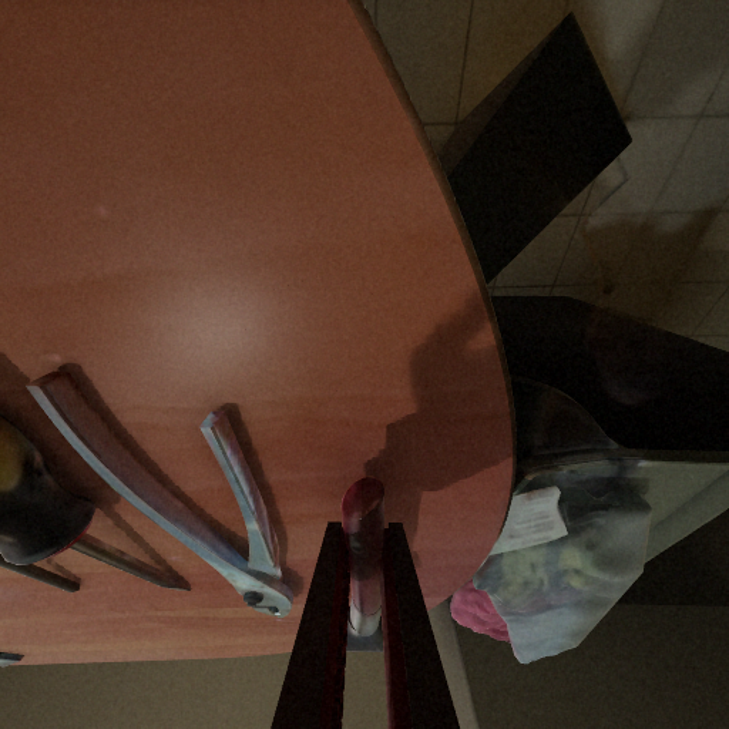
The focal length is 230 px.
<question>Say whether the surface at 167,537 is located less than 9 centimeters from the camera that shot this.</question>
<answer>No</answer>
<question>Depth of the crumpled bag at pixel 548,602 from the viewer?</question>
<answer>18.3 centimeters</answer>
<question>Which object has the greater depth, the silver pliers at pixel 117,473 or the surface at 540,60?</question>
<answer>The surface at 540,60</answer>
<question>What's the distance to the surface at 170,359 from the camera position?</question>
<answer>6.7 centimeters</answer>
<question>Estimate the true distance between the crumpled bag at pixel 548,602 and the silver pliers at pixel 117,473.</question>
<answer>29.4 centimeters</answer>
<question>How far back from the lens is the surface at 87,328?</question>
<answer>6.2 centimeters</answer>
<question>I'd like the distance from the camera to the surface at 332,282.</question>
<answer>5.6 centimeters</answer>
